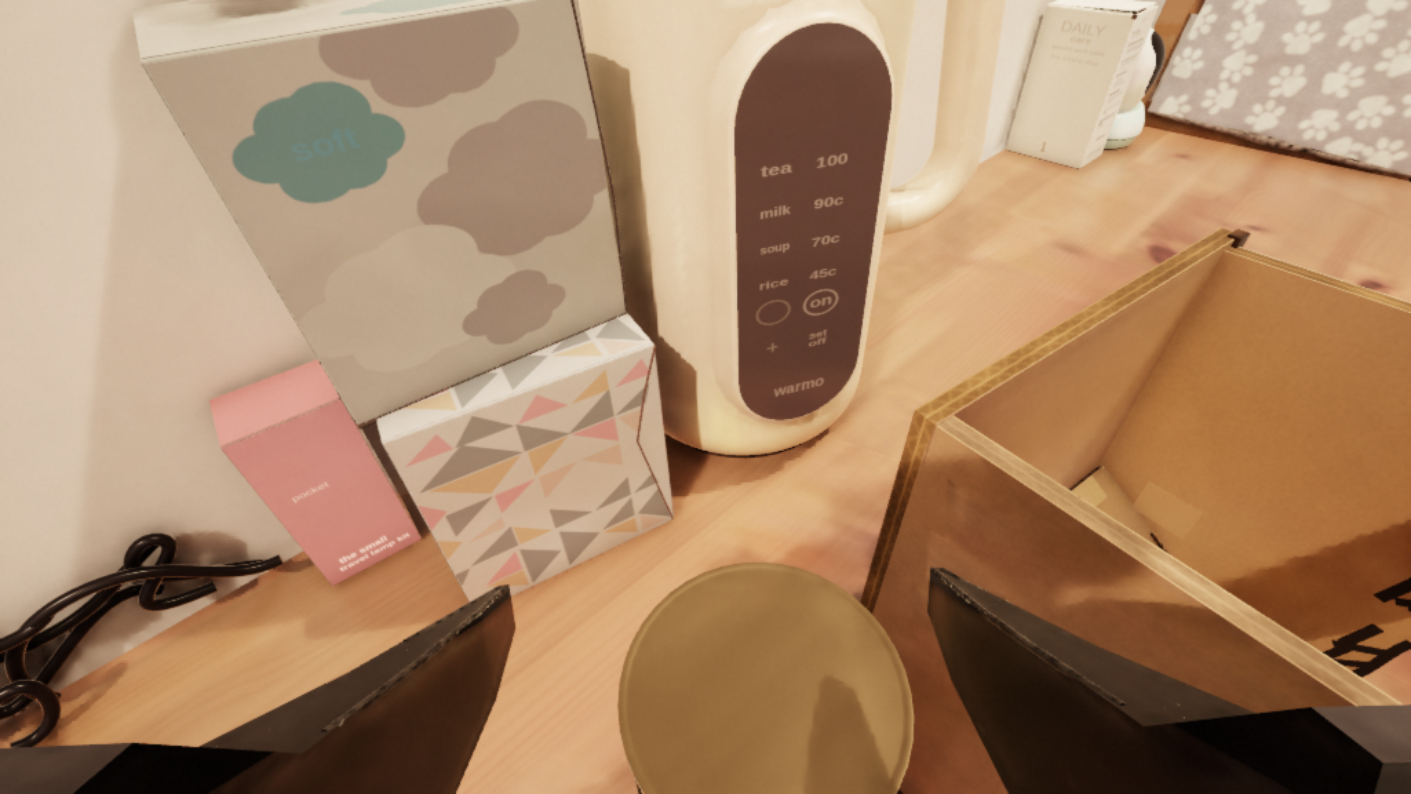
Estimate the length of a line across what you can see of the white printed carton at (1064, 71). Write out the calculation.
Physical span ≈ 10.0 cm
Edge pixels: (1030, 62), (1126, 89)
Span in the image = √((1126 − 1030)² + (89 − 62)²) = 100 px
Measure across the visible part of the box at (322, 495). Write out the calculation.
Physical span ≈ 10.9 cm
Edge pixels: (258, 382), (365, 569)
Span in the image = √((365 − 258)² + (569 − 382)²) = 215 px
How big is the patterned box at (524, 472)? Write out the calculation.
Physical span ≈ 10.9 cm
Edge pixels: (421, 516), (662, 414)
Span in the image = √((662 − 421)² + (516 − 414)²) = 262 px
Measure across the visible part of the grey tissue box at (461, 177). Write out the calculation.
Physical span ≈ 11.7 cm
Edge pixels: (235, 220), (604, 151)
Span in the image = √((604 − 235)² + (220 − 151)²) = 375 px
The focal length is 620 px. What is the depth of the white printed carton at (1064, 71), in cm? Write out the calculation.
Depth = focal length × physical span ÷ span in the image = 620 × 10.0 ÷ 100 = 62.0 cm
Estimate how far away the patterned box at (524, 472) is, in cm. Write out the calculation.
Depth = focal length × physical span ÷ span in the image = 620 × 10.9 ÷ 262 = 25.8 cm
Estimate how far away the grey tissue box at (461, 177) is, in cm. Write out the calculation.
Depth = focal length × physical span ÷ span in the image = 620 × 11.7 ÷ 375 = 19.3 cm
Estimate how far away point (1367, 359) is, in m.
0.186
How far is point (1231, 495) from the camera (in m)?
0.233
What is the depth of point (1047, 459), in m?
0.221
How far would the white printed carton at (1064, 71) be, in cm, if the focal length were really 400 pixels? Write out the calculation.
Depth = focal length × physical span ÷ span in the image = 400 × 10.0 ÷ 100 = 40.0 cm
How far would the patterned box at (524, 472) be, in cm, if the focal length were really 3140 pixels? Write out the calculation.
Depth = focal length × physical span ÷ span in the image = 3140 × 10.9 ÷ 262 = 130.6 cm
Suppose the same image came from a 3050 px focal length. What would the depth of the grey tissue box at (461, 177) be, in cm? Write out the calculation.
Depth = focal length × physical span ÷ span in the image = 3050 × 11.7 ÷ 375 = 95.2 cm
